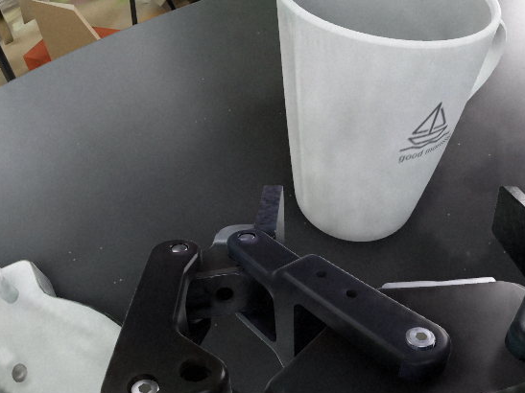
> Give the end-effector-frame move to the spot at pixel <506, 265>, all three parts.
75 millimeters right, 52 millimeters down, 18 millimeters forward.
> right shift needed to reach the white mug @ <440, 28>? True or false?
True.
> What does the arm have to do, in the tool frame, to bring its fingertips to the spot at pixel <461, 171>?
62 millimeters right, 19 millimeters down, 76 millimeters forward.
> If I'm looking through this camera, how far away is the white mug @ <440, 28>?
About 179 millimeters.
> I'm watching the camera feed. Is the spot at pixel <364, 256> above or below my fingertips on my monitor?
Below.
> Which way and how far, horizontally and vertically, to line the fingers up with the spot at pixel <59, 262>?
172 millimeters left, 50 millimeters down.
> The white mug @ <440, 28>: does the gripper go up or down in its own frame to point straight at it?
Up.
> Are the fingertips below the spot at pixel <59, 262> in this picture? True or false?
False.
